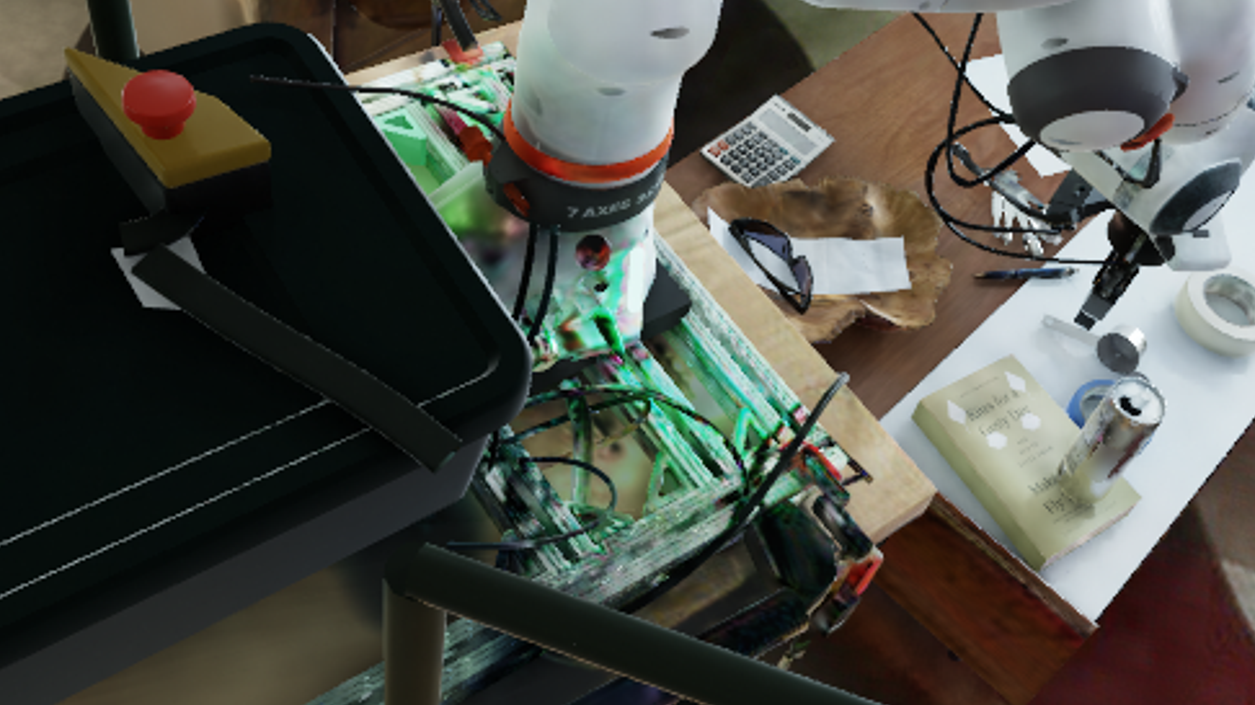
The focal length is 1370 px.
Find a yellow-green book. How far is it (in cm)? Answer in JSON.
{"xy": [1016, 463], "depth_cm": 142.4}
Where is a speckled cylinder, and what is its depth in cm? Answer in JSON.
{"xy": [1124, 437], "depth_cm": 130.7}
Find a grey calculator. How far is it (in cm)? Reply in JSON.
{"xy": [778, 130], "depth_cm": 169.7}
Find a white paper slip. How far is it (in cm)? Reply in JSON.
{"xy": [848, 269], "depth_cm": 156.5}
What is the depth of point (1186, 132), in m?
1.043
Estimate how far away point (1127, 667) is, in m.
1.788
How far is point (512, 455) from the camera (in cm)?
95.9
